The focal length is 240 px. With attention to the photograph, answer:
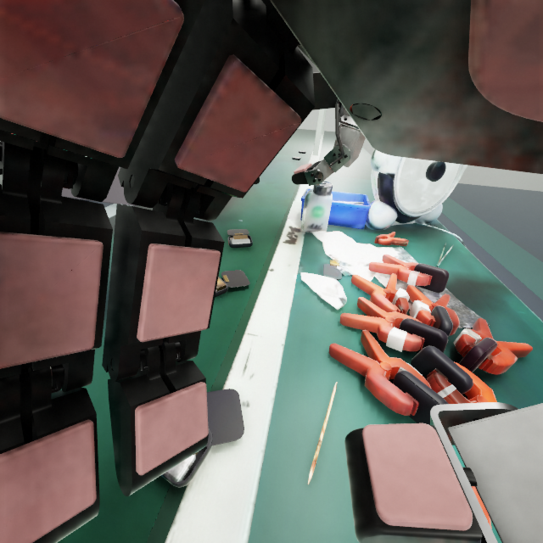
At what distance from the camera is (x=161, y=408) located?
74 millimetres

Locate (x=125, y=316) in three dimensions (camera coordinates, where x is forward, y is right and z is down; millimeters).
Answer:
(70, -43, 13)

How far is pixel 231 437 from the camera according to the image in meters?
0.17

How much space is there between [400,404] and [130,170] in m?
0.22

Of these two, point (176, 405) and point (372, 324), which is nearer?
point (176, 405)

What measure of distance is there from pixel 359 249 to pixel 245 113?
404 millimetres

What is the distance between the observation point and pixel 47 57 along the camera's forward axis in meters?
0.04

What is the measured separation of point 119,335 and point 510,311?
0.43 m

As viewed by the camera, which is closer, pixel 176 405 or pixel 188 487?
pixel 176 405

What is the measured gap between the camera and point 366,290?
321mm

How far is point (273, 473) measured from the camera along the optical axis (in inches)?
6.29

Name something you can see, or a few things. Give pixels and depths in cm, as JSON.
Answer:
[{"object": "red clamp", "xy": [382, 372], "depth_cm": 20.2}, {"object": "small white paper", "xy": [327, 284], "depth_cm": 32.8}, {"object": "large white sheet", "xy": [354, 257], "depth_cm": 39.9}]

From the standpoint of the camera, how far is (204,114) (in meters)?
0.05

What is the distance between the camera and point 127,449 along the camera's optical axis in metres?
0.07

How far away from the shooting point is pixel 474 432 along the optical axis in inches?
2.70

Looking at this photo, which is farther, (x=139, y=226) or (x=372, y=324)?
(x=372, y=324)

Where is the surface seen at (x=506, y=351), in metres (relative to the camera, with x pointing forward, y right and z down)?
(0.227, 0.224, 0.076)
